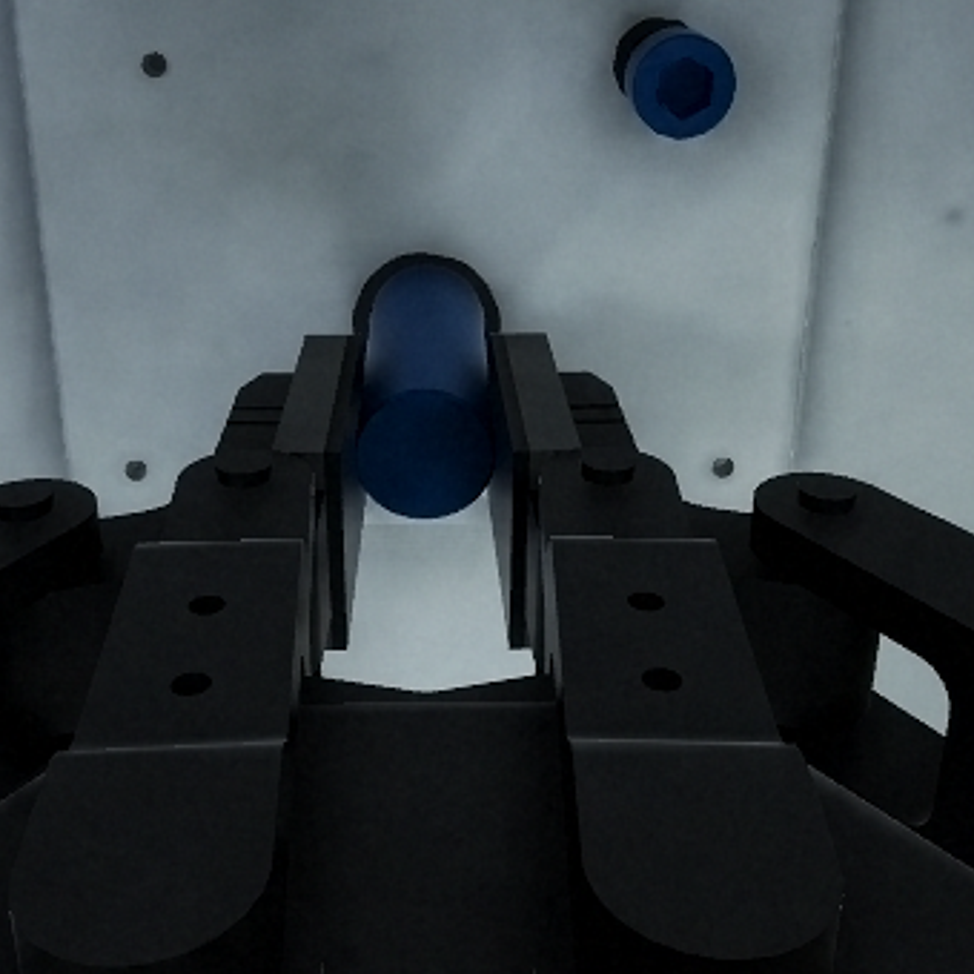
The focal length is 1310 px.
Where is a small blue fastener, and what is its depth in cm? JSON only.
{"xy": [680, 93], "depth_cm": 16.6}
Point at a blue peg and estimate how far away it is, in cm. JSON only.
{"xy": [442, 471], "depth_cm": 14.6}
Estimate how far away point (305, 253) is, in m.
0.188
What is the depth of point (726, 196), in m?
0.185
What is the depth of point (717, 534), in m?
0.117
